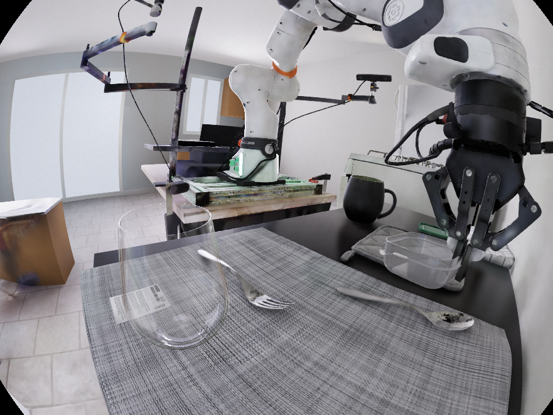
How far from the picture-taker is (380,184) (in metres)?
0.492

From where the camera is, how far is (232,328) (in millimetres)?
187

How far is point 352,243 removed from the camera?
40.9 centimetres

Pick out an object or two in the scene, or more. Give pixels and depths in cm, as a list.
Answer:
- spoon [464, 321]: 16.9 cm
- fork [258, 296]: 23.3 cm
- clear stemless glass [162, 288]: 11.7 cm
- mug [361, 192]: 49.5 cm

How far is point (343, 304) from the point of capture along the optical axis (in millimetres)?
232

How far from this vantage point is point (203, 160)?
90.0 centimetres

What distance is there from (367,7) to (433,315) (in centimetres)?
49.8

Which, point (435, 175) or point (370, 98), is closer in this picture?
point (435, 175)

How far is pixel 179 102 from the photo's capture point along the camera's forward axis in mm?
715

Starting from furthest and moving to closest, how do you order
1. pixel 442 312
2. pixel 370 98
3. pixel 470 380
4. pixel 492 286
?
1. pixel 370 98
2. pixel 492 286
3. pixel 442 312
4. pixel 470 380

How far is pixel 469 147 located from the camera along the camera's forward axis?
0.146 metres

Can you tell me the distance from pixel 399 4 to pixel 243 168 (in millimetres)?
617

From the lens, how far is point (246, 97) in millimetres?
645

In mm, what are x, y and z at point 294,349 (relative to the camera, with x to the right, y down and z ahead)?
(15, 123, 169)

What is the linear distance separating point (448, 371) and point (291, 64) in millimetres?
764

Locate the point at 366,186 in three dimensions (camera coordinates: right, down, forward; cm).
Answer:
(20.7, -4.8, 49.0)

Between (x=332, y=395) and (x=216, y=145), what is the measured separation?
112.0cm

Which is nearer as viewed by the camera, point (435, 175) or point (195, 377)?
point (195, 377)
